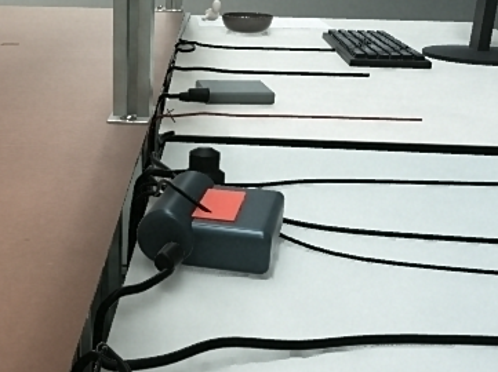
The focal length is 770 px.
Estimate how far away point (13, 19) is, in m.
1.695
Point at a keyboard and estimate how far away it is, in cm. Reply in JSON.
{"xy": [359, 54], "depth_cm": 125.5}
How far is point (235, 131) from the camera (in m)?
0.839
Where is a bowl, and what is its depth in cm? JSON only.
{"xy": [258, 19], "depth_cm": 160.8}
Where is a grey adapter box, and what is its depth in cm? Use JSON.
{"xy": [235, 229], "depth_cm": 48.1}
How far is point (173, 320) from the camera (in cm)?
43.2
